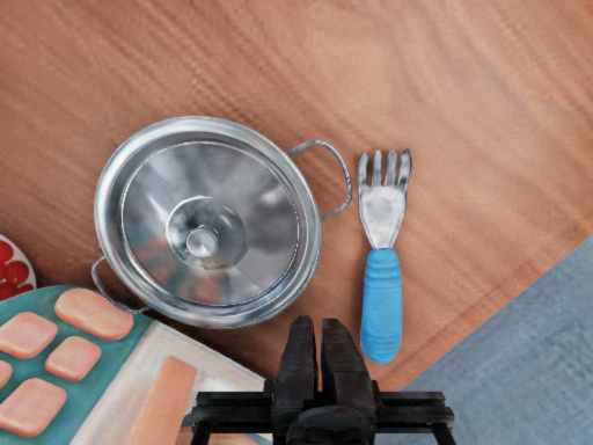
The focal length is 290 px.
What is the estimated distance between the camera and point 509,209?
161 mm

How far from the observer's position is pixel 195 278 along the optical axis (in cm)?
13.8

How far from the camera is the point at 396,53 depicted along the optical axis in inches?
5.30

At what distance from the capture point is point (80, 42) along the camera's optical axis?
0.435 ft

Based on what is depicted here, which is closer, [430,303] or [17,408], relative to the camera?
[17,408]

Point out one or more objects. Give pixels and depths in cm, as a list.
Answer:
- fork (374, 208): 15.7 cm
- silver pan (336, 154): 12.5 cm

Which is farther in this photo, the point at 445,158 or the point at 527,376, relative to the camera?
the point at 527,376

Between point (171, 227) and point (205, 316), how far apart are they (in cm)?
4.9

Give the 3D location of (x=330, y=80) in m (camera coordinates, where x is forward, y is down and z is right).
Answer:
(0.138, -0.067, 0.016)

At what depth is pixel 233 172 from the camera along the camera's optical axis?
0.402 feet

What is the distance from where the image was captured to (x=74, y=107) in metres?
0.142

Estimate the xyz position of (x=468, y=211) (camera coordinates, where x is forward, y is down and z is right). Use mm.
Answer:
(161, -6, 95)

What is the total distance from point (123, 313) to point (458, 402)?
0.274 m

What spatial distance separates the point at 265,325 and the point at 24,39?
189 millimetres

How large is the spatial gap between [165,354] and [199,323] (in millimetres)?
28

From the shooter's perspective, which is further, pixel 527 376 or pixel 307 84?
pixel 527 376

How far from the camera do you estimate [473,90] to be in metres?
0.140

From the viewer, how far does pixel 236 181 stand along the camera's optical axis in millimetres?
123
